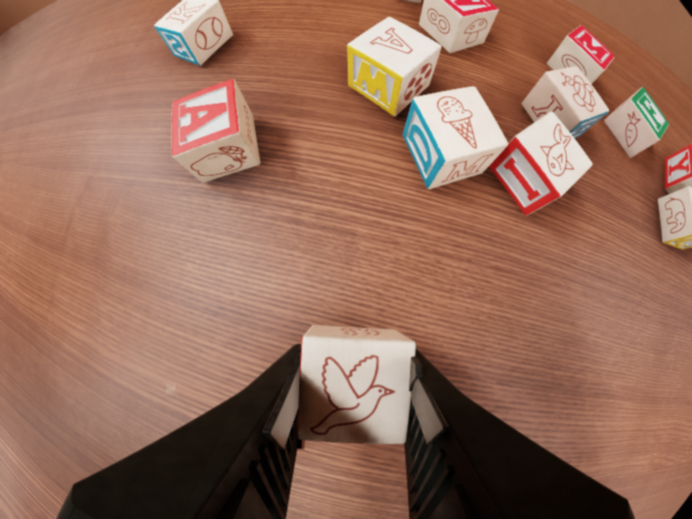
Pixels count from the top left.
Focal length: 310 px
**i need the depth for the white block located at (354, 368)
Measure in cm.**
7.7cm

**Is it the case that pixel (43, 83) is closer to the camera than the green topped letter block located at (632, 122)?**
nope

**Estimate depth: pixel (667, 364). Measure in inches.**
4.5in

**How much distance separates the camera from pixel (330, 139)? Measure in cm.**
13.8cm

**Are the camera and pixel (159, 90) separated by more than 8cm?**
yep

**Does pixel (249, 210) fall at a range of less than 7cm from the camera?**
nope

